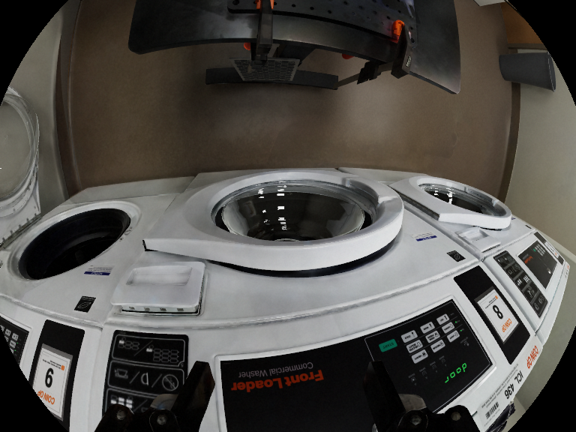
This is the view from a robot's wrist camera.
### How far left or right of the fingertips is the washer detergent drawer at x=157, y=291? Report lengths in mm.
left: 171 millimeters

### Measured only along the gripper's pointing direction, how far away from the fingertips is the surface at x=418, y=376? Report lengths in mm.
~43 millimeters

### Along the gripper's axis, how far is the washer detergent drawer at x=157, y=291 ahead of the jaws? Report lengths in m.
~0.125 meters

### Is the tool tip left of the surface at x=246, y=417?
no

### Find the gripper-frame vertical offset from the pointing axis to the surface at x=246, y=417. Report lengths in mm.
down: 105 millimeters

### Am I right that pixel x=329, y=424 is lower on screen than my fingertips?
yes

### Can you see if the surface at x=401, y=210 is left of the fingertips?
no

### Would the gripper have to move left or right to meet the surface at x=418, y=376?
right

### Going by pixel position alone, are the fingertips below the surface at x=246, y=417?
no

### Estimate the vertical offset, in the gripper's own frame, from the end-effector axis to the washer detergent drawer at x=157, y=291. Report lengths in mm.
down: 31 millimeters

